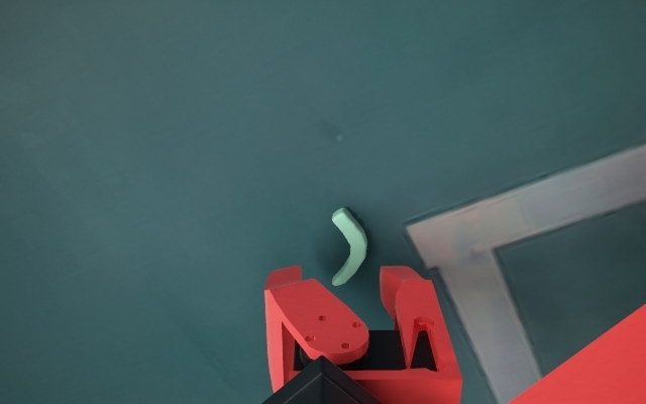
Operator: What distance separates the surface at <180, 241> from the camera? I need it in metres.
Robot: The surface at <180, 241> has a depth from the camera of 0.221 m.
Operator: What distance separates the surface at <383, 371> from the camera? I need it in metres.
Robot: The surface at <383, 371> has a depth from the camera of 0.136 m.
Operator: What distance separates the surface at <588, 230> from the camera? I need it in metres.
Robot: The surface at <588, 230> has a depth from the camera of 0.203 m.
Operator: What distance separates the surface at <493, 392> from the camera? I need it in metres.
Robot: The surface at <493, 392> has a depth from the camera of 0.242 m.
Operator: What distance separates the surface at <181, 167> from the camera? I need it in metres.
Robot: The surface at <181, 167> has a depth from the camera of 0.206 m.
Operator: What distance separates the surface at <297, 115> from the camera? I need it in metres.
Robot: The surface at <297, 115> has a depth from the camera of 0.193 m.
Operator: Compute the depth of the surface at <15, 1> in camera coordinates. I need it in metres.
Robot: Relative to the camera, the surface at <15, 1> sits at a depth of 0.184 m.
